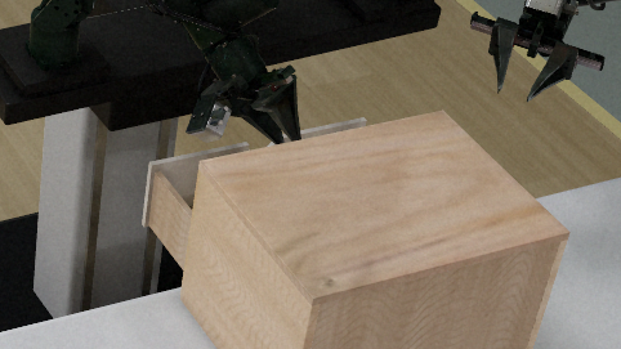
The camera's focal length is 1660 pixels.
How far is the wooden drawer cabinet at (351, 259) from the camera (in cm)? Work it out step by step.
Real size ≈ 43.5 cm
Edge pixels: (188, 309), (540, 203)
Size in the image = √((540 − 188)² + (309 − 203)²) = 368 px
Distance = focal length × real size ÷ size in the image = 1660 × 43.5 ÷ 368 = 196.2 cm
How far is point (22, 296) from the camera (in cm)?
275.9
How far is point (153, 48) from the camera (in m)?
2.15
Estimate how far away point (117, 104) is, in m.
2.29
